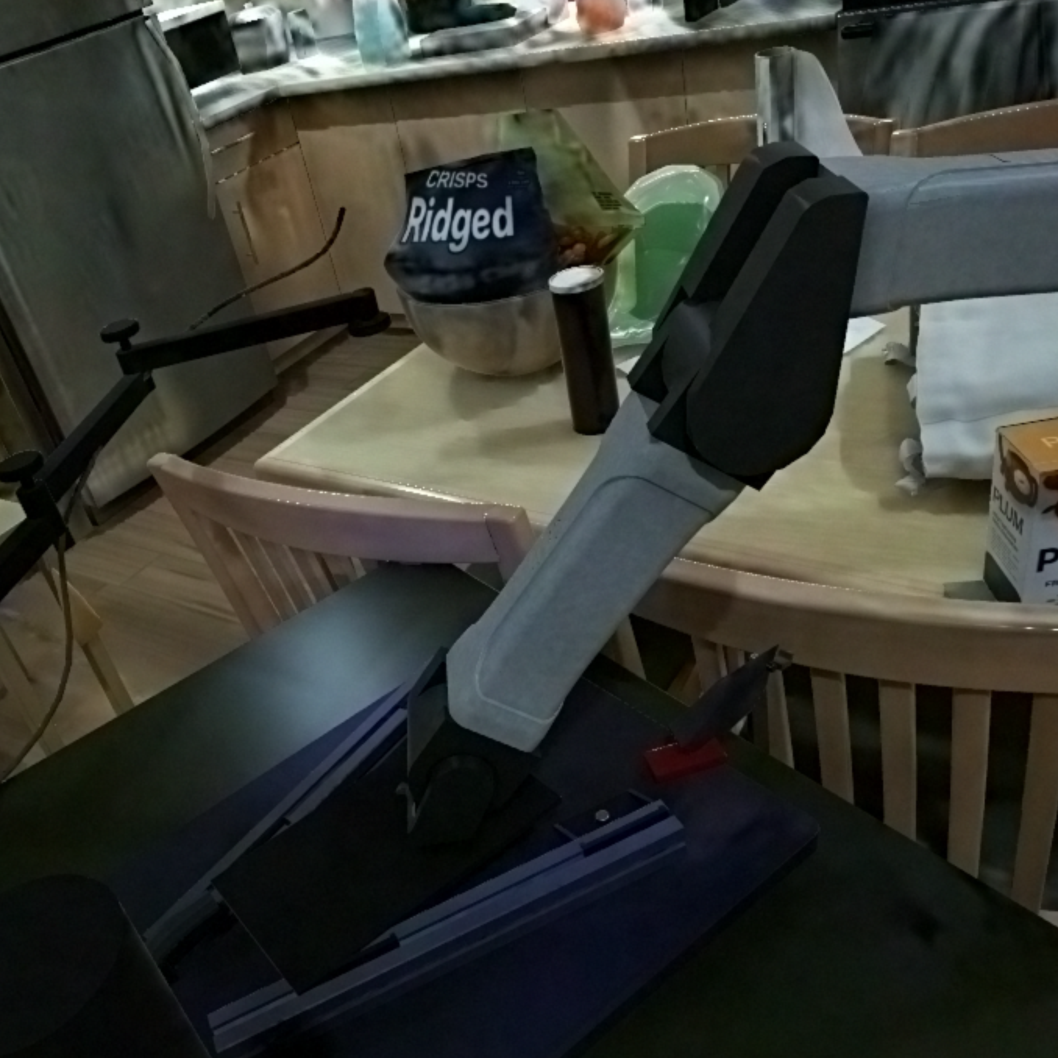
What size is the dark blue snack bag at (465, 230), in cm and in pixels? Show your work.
Physical size ~ 15.4 cm
Edges: (449, 162), (482, 302)
Size in pixels = sqrt((482 - 449)**2 + (302 - 162)**2) = 144 px
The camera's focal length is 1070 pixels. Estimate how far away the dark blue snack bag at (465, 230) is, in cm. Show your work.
Depth = focal length * physical size / size in pixels = 1070 * 15.4 / 144 = 114.4 cm
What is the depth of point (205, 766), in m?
0.806
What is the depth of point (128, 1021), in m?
0.163
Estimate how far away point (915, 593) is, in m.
0.845
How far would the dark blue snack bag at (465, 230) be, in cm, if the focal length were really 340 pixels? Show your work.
Depth = focal length * physical size / size in pixels = 340 * 15.4 / 144 = 36.4 cm
